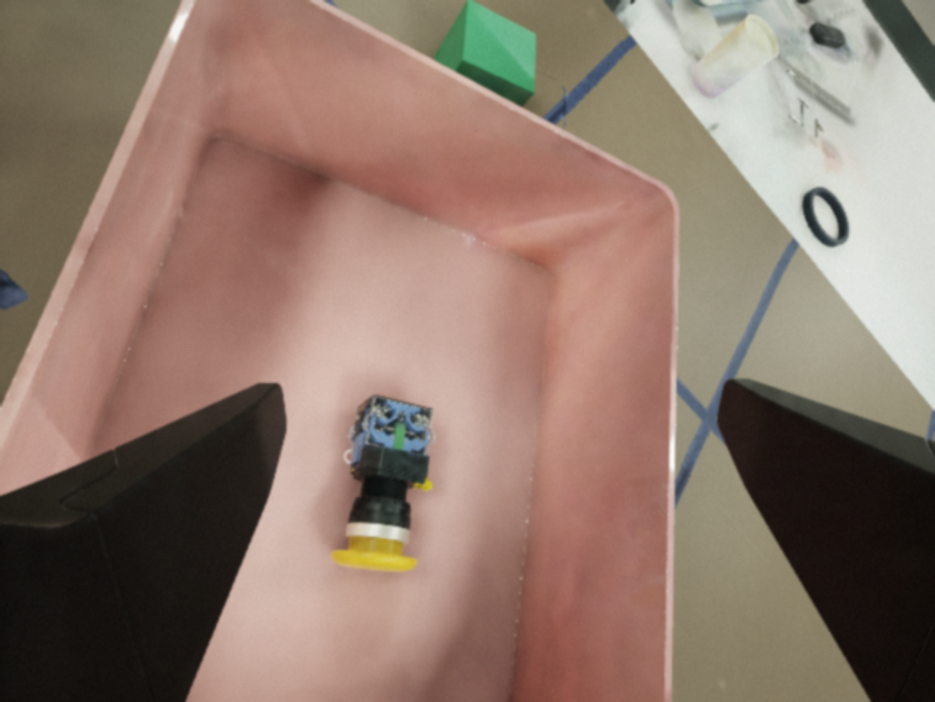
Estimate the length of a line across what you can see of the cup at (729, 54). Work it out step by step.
Physical span ~ 4.9 cm
Edges: (718, 42), (748, 74)
Span in pixels = sqrt((748 - 718)**2 + (74 - 42)**2) = 44 px
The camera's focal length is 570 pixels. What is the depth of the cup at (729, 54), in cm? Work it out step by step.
Distance from the camera = focal length * physical span / span in pixels = 570 * 4.9 / 44 = 63.5 cm
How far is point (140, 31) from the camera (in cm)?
29.8
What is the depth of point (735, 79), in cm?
64.9
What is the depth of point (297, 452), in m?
0.274
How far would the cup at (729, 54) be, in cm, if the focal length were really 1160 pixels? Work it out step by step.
Distance from the camera = focal length * physical span / span in pixels = 1160 * 4.9 / 44 = 129.2 cm
